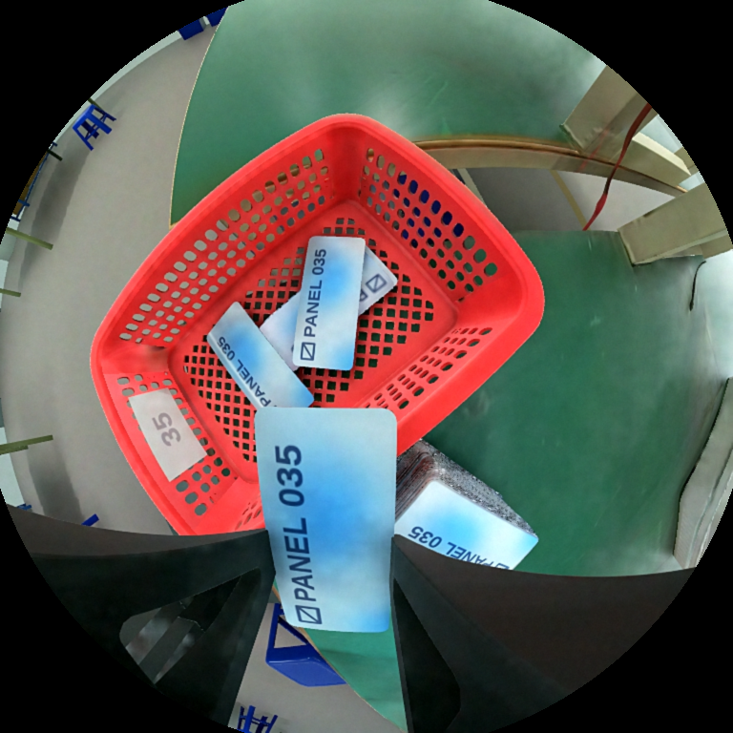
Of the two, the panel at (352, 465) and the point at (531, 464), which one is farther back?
The point at (531, 464)
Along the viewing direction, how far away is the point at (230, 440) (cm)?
16.0 centimetres
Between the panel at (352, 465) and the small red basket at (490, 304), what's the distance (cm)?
10.6 centimetres
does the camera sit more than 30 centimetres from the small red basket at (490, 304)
No
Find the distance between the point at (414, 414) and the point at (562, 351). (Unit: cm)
14.3 centimetres
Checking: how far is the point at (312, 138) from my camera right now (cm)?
10.4 centimetres
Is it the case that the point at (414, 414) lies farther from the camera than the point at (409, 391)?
No
